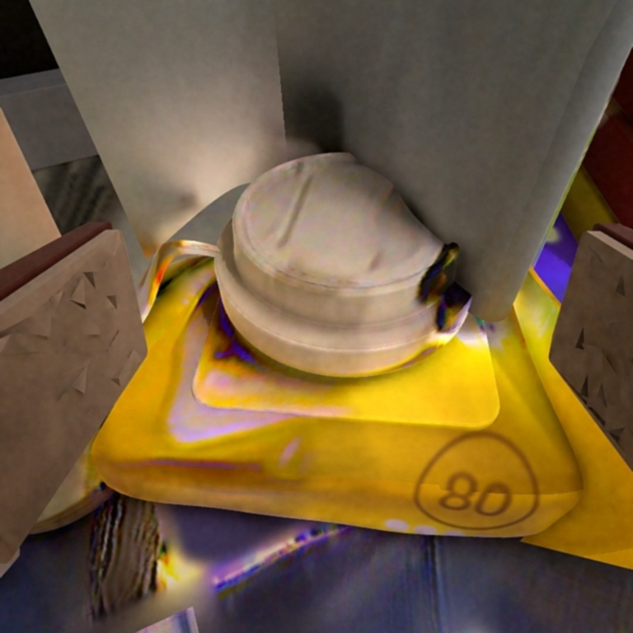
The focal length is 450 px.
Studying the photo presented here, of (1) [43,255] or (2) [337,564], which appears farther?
(2) [337,564]

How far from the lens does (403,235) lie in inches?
5.61

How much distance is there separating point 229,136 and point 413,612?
178 mm

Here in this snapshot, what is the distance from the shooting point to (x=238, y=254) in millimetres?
140

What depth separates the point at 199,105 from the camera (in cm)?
16.1

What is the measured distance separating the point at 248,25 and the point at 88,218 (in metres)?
0.17

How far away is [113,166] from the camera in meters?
0.17

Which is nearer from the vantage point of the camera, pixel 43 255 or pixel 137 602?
pixel 43 255

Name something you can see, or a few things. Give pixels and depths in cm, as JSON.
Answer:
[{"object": "white round container", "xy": [367, 292], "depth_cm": 12.3}]

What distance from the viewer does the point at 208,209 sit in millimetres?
280

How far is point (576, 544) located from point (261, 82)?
18.4 cm

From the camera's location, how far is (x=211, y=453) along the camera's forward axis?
0.434 ft

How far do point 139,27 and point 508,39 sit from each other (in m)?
0.11

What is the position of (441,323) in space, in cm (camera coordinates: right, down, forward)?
(3.7, 0.2, 13.4)

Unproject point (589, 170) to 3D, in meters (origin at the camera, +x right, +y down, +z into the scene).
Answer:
(0.148, -0.079, 0.245)

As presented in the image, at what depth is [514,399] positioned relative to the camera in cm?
14.3

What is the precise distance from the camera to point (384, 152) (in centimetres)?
15.8

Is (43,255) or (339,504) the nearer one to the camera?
(43,255)
